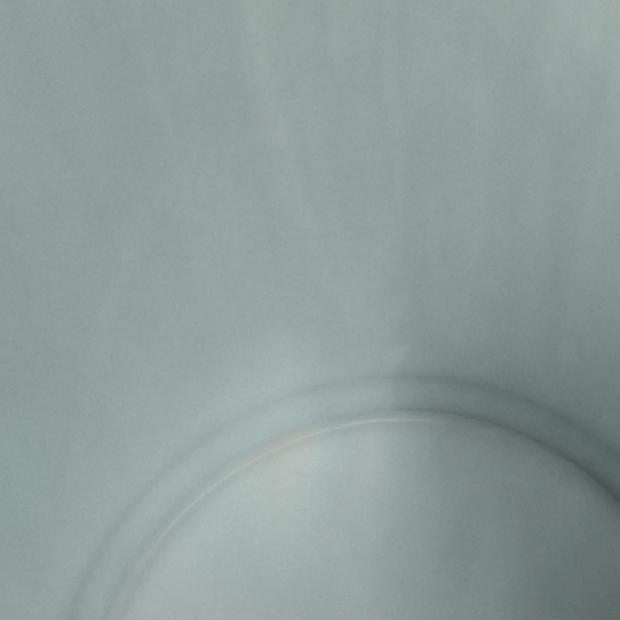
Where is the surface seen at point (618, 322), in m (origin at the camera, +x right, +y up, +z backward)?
(0.028, -0.001, -0.146)

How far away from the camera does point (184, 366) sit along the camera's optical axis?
6.10 inches

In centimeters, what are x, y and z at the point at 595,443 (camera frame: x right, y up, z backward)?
(2.9, -1.3, -16.5)

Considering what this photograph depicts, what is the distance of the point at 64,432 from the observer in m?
0.146

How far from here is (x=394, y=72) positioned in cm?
12.7

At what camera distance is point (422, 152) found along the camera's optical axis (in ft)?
0.446

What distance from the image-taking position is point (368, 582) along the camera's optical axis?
0.534 feet

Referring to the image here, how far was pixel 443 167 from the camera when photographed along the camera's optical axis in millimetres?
137

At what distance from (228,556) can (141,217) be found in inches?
1.74

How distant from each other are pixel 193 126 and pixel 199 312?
0.083 feet

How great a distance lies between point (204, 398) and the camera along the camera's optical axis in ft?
0.528

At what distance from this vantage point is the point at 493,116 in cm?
13.0

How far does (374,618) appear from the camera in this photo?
161 mm

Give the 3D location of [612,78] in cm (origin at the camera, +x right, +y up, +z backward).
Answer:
(2.3, 1.7, -12.0)

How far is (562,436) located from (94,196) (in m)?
0.061

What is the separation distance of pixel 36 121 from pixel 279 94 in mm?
20
